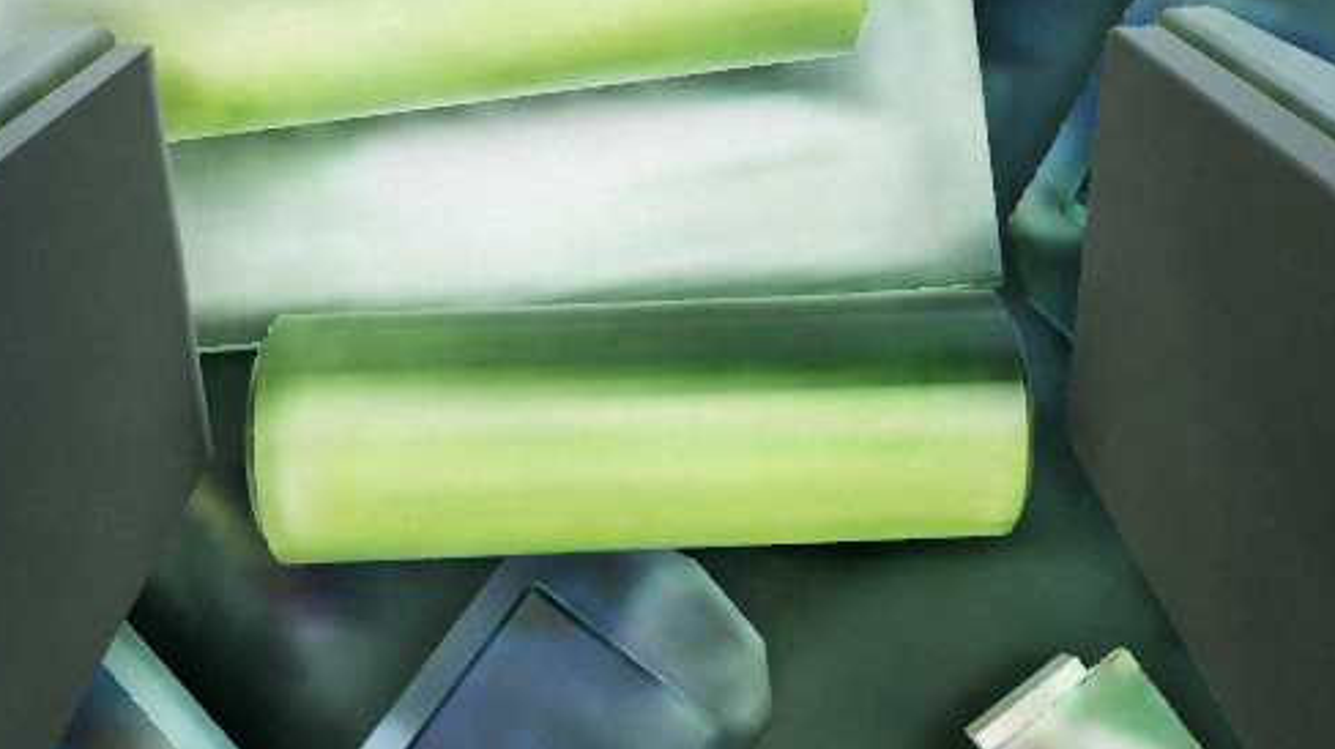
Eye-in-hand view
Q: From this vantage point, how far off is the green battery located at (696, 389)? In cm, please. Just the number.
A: 9.0
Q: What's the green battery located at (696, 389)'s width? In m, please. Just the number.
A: 0.016
